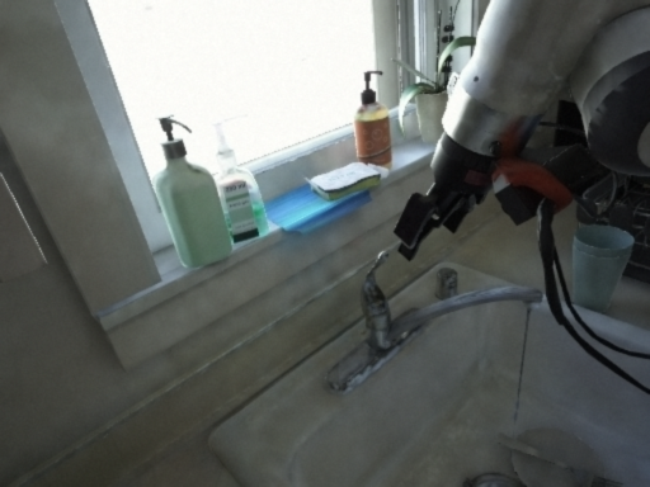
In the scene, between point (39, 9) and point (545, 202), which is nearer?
point (545, 202)

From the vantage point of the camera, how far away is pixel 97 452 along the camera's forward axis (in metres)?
0.588

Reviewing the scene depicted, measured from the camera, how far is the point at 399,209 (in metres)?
0.883

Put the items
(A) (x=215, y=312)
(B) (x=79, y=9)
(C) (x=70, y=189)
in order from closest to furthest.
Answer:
(C) (x=70, y=189)
(B) (x=79, y=9)
(A) (x=215, y=312)

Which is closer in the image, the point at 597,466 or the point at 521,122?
the point at 521,122

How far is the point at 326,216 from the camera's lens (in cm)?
69.9

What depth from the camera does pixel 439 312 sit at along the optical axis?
67.6 cm

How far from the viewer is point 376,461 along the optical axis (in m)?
0.753

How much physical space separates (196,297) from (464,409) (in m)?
0.581

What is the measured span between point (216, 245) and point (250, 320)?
0.190 m

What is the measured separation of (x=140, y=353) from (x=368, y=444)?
404mm

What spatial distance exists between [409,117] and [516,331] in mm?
506

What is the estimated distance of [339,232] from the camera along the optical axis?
78.0cm

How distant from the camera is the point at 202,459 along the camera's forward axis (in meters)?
0.633

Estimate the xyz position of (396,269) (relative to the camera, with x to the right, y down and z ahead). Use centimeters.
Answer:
(15.7, 5.7, 94.7)

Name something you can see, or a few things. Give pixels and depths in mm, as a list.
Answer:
- sponge (326, 184): 740 mm
- faucet (352, 369): 720 mm
- light blue cup (602, 239): 786 mm
- orange soap bottle (375, 137): 781 mm
- flat blue sheet (298, 208): 719 mm
- large green pump bottle (192, 202): 547 mm

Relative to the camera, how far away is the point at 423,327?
31.62 inches

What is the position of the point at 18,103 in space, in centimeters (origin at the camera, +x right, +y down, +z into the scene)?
(-29.8, -13.6, 42.1)
